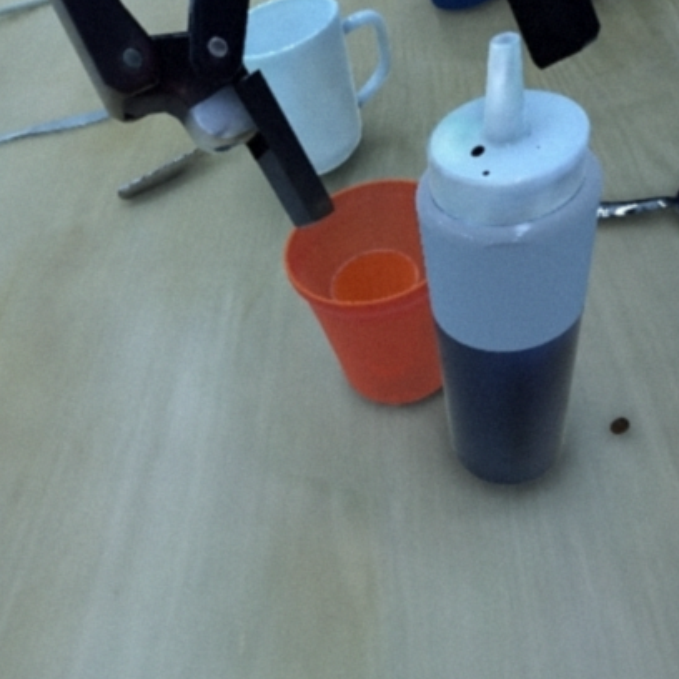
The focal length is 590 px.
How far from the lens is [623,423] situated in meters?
0.257

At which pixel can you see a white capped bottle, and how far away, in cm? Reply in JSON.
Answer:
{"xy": [511, 383], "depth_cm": 19.4}

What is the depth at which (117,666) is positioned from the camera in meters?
0.239

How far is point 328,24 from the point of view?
1.219ft

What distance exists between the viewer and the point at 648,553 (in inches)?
8.84

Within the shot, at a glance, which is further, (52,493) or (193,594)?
(52,493)

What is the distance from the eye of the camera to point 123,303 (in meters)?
0.397

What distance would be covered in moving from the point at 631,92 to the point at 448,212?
325mm

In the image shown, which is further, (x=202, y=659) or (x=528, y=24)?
(x=202, y=659)

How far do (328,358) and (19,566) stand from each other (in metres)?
0.193

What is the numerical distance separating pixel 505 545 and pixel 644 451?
73mm

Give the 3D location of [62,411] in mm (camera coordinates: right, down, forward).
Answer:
(-167, 45, 346)

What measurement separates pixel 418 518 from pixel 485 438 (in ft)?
0.177

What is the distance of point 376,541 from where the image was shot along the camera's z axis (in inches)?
9.88

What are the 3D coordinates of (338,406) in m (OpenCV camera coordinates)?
(-0.001, 0.036, 0.302)

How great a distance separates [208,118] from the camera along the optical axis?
0.479 feet

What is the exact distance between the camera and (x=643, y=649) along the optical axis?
0.668 ft

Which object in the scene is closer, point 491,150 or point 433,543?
point 491,150
